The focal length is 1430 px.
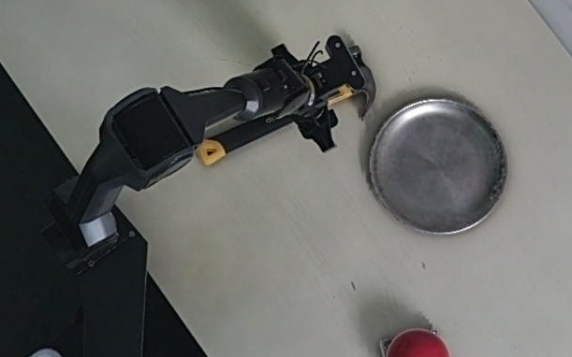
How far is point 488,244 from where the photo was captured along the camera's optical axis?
6.811 ft

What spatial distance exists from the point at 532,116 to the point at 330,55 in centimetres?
35.1

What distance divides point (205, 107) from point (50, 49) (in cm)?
49.1

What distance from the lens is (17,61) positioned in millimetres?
2096

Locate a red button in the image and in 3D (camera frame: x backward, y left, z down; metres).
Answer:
(426,356), at (-1.967, -0.194, 0.246)

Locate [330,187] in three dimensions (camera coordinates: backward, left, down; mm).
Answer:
(-2082, -66, 13)

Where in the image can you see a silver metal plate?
(417, 149)

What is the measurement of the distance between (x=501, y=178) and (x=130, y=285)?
558mm

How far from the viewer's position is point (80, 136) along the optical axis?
208.0cm

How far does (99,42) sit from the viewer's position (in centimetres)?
210.6

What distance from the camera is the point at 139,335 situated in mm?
2011

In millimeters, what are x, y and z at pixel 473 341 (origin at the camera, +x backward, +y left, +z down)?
(-2050, -269, 235)

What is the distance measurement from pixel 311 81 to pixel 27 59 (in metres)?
0.440

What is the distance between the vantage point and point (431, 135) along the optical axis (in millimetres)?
2100

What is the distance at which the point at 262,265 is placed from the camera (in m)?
2.058

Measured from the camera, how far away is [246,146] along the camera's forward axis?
208.7 cm
